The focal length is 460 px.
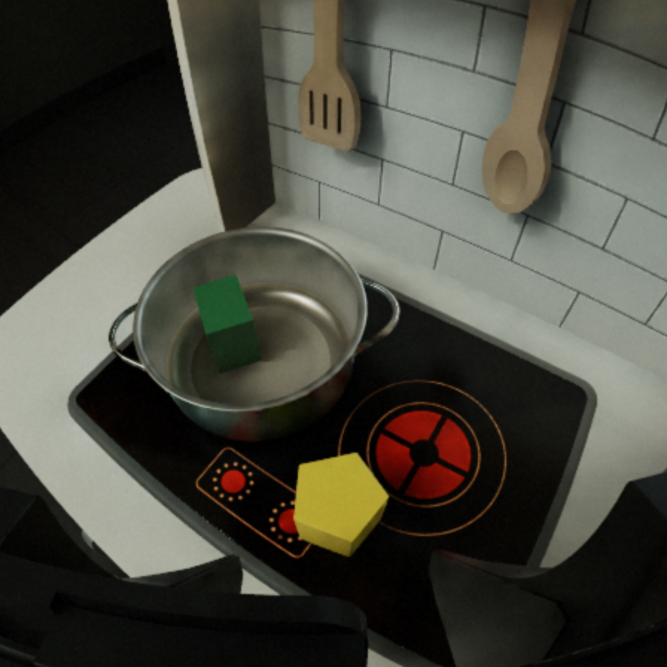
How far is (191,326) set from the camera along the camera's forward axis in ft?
0.928

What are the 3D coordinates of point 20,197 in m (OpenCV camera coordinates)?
(-1.129, -0.460, 1.330)

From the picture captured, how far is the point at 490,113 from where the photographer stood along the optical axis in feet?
0.706

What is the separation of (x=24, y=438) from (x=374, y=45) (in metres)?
0.315

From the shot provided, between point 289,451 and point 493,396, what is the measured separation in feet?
0.394

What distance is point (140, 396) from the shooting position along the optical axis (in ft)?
0.837

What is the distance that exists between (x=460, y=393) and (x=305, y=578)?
13.3 centimetres

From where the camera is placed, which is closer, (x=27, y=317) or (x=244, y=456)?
(x=244, y=456)

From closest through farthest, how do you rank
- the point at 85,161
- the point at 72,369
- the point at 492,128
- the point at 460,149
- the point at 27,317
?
the point at 492,128 < the point at 460,149 < the point at 72,369 < the point at 27,317 < the point at 85,161

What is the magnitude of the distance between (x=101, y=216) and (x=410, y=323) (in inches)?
49.57

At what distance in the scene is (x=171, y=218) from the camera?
1.180 feet

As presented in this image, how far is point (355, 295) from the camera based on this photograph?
238 millimetres

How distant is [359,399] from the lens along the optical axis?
0.841 feet

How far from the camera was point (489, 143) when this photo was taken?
0.210m

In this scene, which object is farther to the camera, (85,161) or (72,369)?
(85,161)

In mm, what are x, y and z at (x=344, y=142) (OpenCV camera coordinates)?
(7, -113, 256)

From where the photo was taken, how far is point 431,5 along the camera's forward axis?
187 mm
